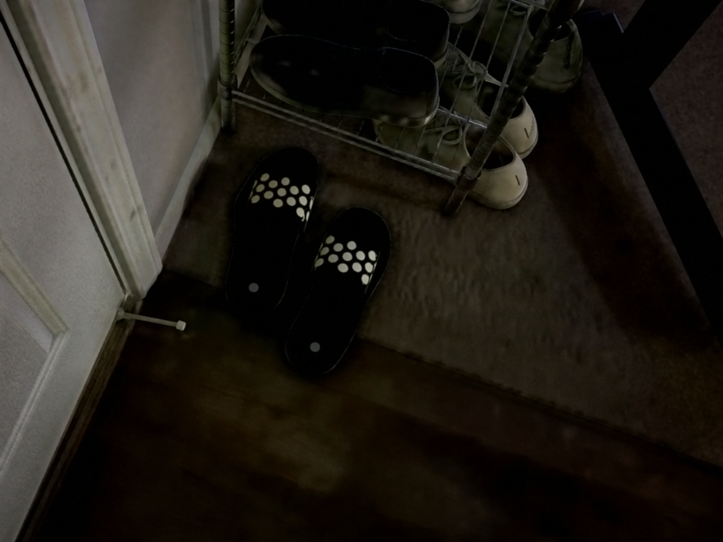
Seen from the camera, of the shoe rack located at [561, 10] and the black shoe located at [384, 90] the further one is the black shoe.
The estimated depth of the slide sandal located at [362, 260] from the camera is 4 feet.
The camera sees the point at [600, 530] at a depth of 4 feet.
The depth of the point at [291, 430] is 4 feet.
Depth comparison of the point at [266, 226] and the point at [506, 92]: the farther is the point at [266, 226].
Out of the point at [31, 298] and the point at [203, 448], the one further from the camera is the point at [203, 448].
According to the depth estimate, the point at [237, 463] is 4 feet from the camera.
